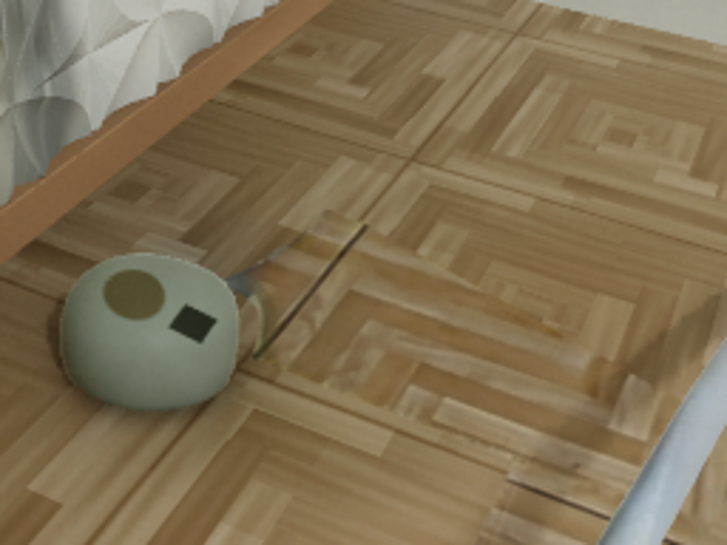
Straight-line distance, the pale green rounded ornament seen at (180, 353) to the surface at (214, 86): 60cm.
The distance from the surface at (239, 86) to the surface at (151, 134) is 20cm.
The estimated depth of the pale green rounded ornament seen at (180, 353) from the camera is 99cm.
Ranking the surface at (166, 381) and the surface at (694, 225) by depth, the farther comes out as the surface at (694, 225).
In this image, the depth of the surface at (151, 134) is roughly 138cm.
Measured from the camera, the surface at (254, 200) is 131cm away.
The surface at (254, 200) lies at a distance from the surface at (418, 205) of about 19cm.
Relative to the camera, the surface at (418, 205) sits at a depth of 134cm.
